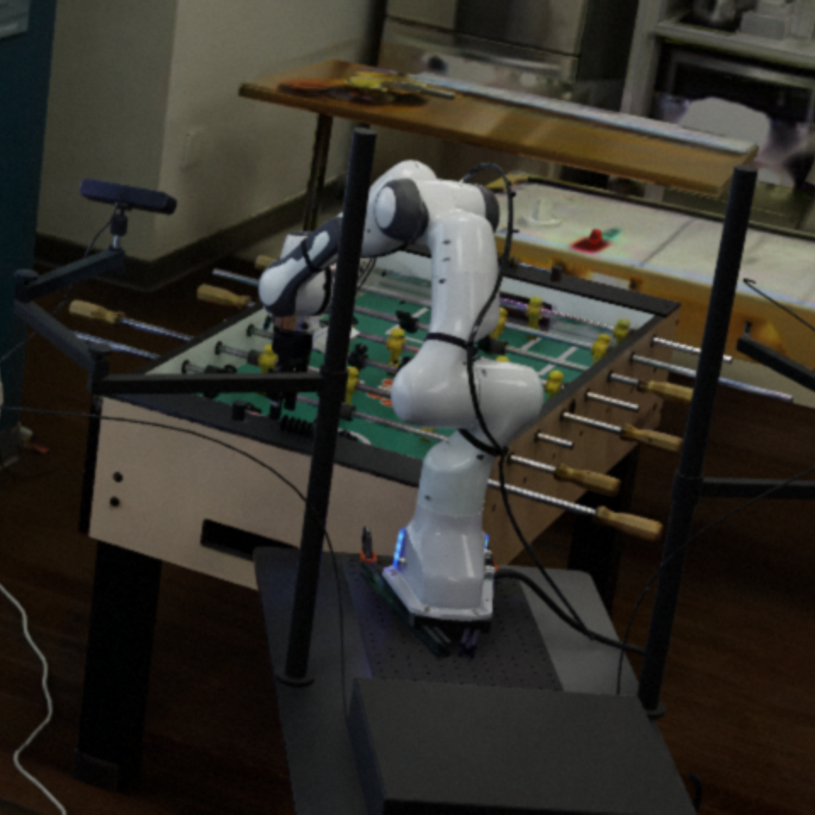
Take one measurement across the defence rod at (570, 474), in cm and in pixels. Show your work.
Physical size: about 21.9 cm
Endpoints: (511, 458), (619, 489)
Apparent size = sqrt((619 - 511)^2 + (489 - 458)^2) = 112 px
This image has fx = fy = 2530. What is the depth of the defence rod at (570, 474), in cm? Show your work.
Depth = focal length * physical size / apparent size = 2530 * 21.9 / 112 = 494.7 cm
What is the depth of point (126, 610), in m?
4.984
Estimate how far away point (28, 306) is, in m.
3.864
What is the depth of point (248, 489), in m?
4.754
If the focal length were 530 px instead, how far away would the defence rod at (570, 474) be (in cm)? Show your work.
Depth = focal length * physical size / apparent size = 530 * 21.9 / 112 = 103.6 cm
